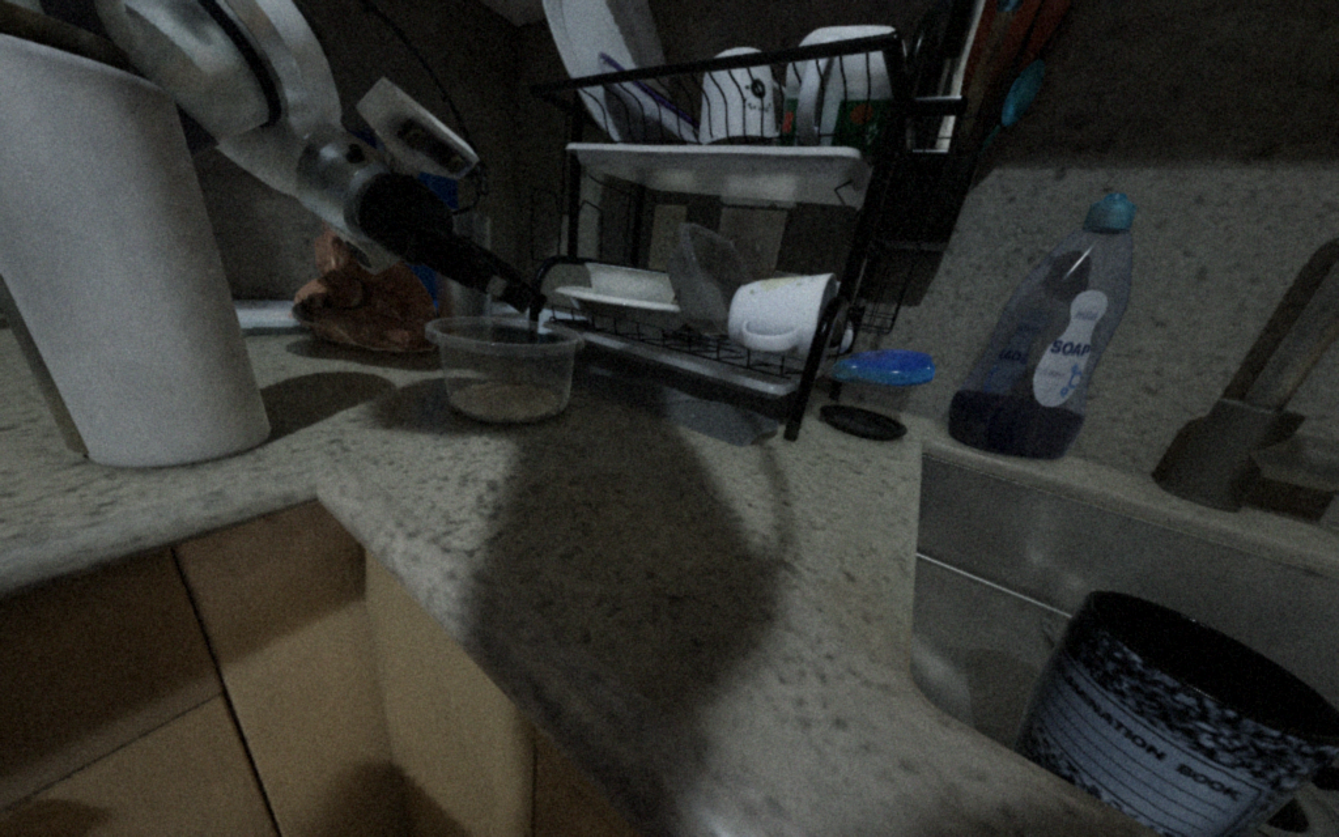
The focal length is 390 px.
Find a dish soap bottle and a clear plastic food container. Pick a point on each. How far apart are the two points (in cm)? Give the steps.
Dish soap bottle: at (1072, 298), depth ≈ 40.1 cm
Clear plastic food container: at (531, 355), depth ≈ 32.2 cm
Gap in the image plane ≈ 53.4 cm
Depth gap = 40.1 − 32.2 = 7.9 cm
Distance = √(gap in the image plane² + depth gap²) = √(53.4² + 7.9²) = 54.0 cm
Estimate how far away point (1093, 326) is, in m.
0.408
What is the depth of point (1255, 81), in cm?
36.9
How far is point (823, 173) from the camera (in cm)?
38.2
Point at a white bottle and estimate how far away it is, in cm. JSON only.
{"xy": [117, 344], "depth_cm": 20.3}
